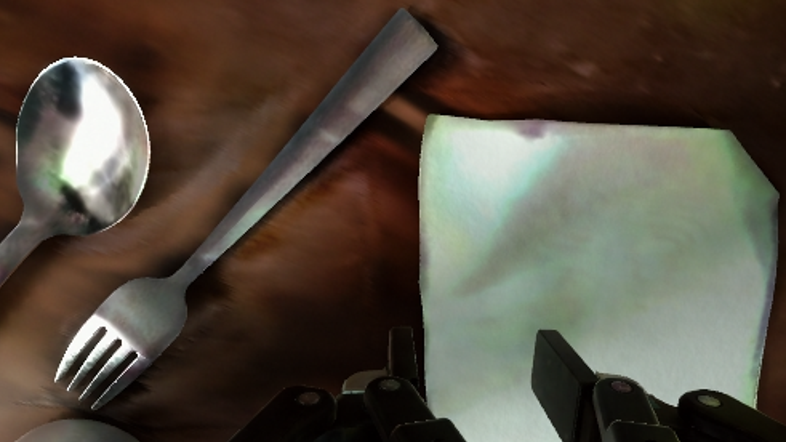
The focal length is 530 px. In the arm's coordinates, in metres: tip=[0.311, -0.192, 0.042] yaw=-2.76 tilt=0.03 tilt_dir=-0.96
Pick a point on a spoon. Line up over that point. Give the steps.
Spoon: pixel (93, 109)
Spot straight below the gripper: (454, 315)
Error right in the picture: about -0.124 m
Error up in the picture: about 0.073 m
Picture right, in the arm's axes = (cos(yaw), sin(yaw)) = (cos(-2.76), sin(-2.76)) = (-0.928, -0.372)
Picture up, in the arm's axes = (-sin(yaw), cos(yaw)) = (0.372, -0.928)
Move = error right * picture right + error up * picture up = -0.124 * (-0.928, -0.372) + 0.073 * (0.372, -0.928) = (0.142, -0.022) m
Target = tip + move = (0.311, -0.192) + (0.142, -0.022) = (0.453, -0.214) m
Distance to move = sqrt(0.142^2 + (-0.022)^2) = 0.144 m
Already lined up (within 0.02 m)? 0.144 >= 0.02, so no
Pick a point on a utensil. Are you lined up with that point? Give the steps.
Utensil: pixel (151, 311)
Spot straight below the gripper: (454, 315)
Error right in the picture: about -0.113 m
Error up in the picture: about 0.004 m
Picture right, in the arm's axes = (cos(yaw), sin(yaw)) = (cos(-2.76), sin(-2.76)) = (-0.928, -0.372)
Picture up, in the arm's axes = (-sin(yaw), cos(yaw)) = (0.372, -0.928)
Move = error right * picture right + error up * picture up = -0.113 * (-0.928, -0.372) + 0.004 * (0.372, -0.928) = (0.106, 0.038) m
Target = tip + move = (0.311, -0.192) + (0.106, 0.038) = (0.417, -0.154) m
Distance to move = sqrt(0.106^2 + 0.038^2) = 0.113 m
Lined up (within 0.02 m)? 0.113 >= 0.02, so no
